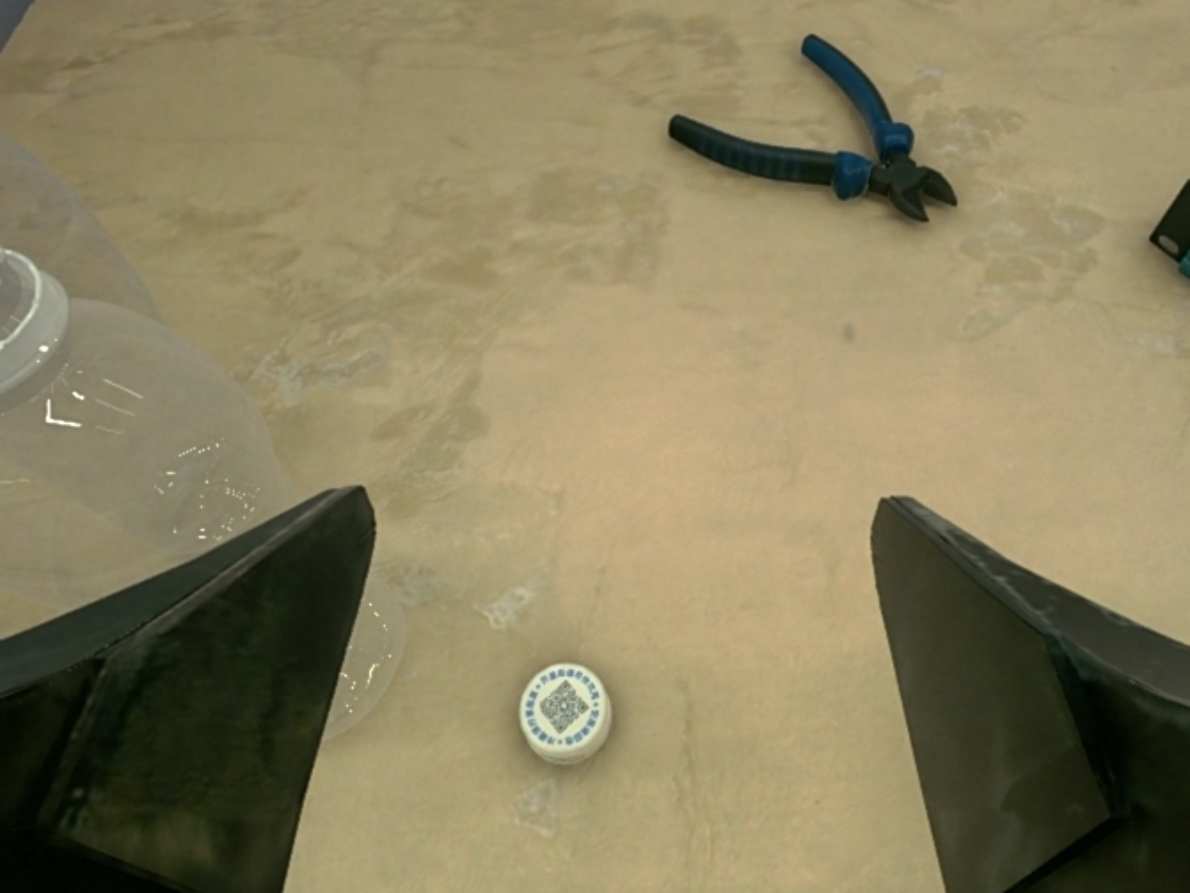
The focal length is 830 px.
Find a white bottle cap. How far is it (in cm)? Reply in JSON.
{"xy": [553, 714], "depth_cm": 27.3}
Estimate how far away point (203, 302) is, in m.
0.39
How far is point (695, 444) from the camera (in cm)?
34.9
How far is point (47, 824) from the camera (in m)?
0.07
